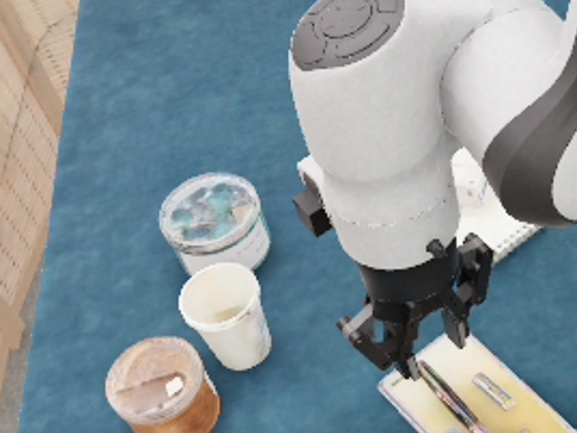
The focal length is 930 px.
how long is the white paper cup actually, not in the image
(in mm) 101
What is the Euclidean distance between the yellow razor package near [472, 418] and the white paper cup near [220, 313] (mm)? 271
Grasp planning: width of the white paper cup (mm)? 65
